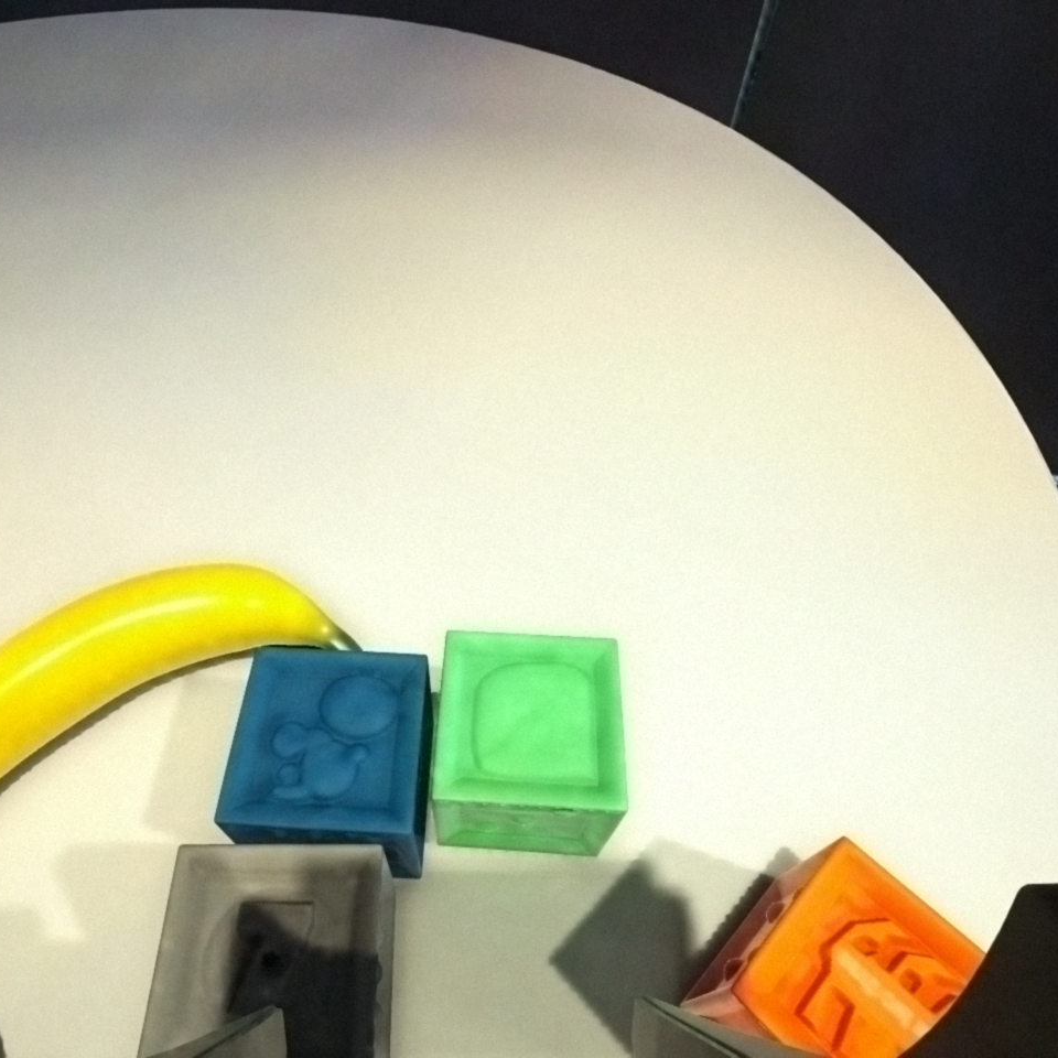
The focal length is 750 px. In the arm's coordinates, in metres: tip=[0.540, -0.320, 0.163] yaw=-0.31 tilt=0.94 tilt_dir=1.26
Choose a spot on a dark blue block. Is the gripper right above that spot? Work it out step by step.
Dark blue block: at (331, 734)
Spot straight below the gripper: (460, 1042)
Error right in the picture ≈ -0.036 m
Error up in the picture ≈ 0.074 m
Picture right, in the arm's axes = (cos(yaw), sin(yaw)) = (cos(-0.31), sin(-0.31)) = (0.952, -0.305)
Picture up, in the arm's axes = (-sin(yaw), cos(yaw)) = (0.305, 0.952)
Move = error right * picture right + error up * picture up = -0.036 * (0.952, -0.305) + 0.074 * (0.305, 0.952) = (-0.012, 0.081) m
New position = tip + move = (0.540, -0.320) + (-0.012, 0.081) = (0.528, -0.239) m
Distance to move = sqrt((-0.012)^2 + 0.081^2) = 0.082 m
Lined up (within 0.02 m)? 0.082 >= 0.02, so no
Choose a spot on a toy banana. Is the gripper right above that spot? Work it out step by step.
Toy banana: at (142, 648)
Spot straight below the gripper: (460, 1042)
Error right in the picture ≈ -0.108 m
Error up in the picture ≈ 0.115 m
Picture right, in the arm's axes = (cos(yaw), sin(yaw)) = (cos(-0.31), sin(-0.31)) = (0.952, -0.305)
Picture up, in the arm's axes = (-sin(yaw), cos(yaw)) = (0.305, 0.952)
Move = error right * picture right + error up * picture up = -0.108 * (0.952, -0.305) + 0.115 * (0.305, 0.952) = (-0.068, 0.142) m
New position = tip + move = (0.540, -0.320) + (-0.068, 0.142) = (0.472, -0.178) m
Distance to move = sqrt((-0.068)^2 + 0.142^2) = 0.157 m
Lined up (within 0.02 m)? 0.157 >= 0.02, so no
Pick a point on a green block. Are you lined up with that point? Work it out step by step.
Green block: at (503, 788)
Spot straight below the gripper: (460, 1042)
Error right in the picture ≈ 0.013 m
Error up in the picture ≈ 0.057 m
Picture right, in the arm's axes = (cos(yaw), sin(yaw)) = (cos(-0.31), sin(-0.31)) = (0.952, -0.305)
Picture up, in the arm's axes = (-sin(yaw), cos(yaw)) = (0.305, 0.952)
Move = error right * picture right + error up * picture up = 0.013 * (0.952, -0.305) + 0.057 * (0.305, 0.952) = (0.030, 0.050) m
New position = tip + move = (0.540, -0.320) + (0.030, 0.050) = (0.570, -0.270) m
Distance to move = sqrt(0.030^2 + 0.050^2) = 0.058 m
Lined up (within 0.02 m)? 0.058 >= 0.02, so no
